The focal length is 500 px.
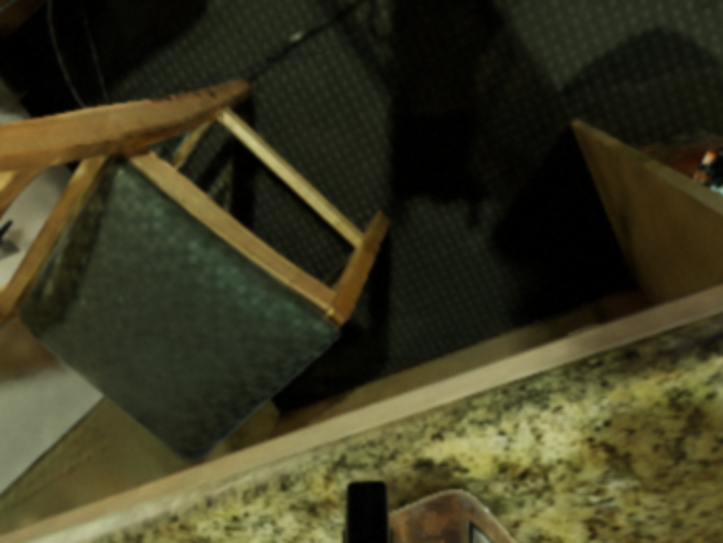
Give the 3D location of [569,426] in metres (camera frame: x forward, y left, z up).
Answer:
(0.359, -0.149, -0.112)

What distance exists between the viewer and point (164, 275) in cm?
76.4

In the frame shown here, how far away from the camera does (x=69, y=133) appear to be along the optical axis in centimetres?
65.2

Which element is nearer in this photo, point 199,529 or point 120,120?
point 199,529

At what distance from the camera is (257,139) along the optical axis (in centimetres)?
108.0

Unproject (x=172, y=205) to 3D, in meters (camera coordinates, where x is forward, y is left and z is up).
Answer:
(0.768, 0.287, 0.098)

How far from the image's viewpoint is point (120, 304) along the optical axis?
0.790 meters

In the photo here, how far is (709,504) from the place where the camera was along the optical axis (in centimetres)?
36.3

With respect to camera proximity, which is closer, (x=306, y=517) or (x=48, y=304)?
(x=306, y=517)

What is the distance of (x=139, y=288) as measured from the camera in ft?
2.542

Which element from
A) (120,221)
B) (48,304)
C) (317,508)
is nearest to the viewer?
(317,508)

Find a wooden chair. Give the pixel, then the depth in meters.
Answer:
[232, 318], 0.777 meters

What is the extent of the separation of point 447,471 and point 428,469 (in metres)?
0.015

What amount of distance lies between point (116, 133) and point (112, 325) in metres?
0.300

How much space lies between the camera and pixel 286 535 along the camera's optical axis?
458mm

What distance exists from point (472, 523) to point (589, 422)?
4.47 inches

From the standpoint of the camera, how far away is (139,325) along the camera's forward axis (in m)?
0.797

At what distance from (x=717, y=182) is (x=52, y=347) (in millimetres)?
1269
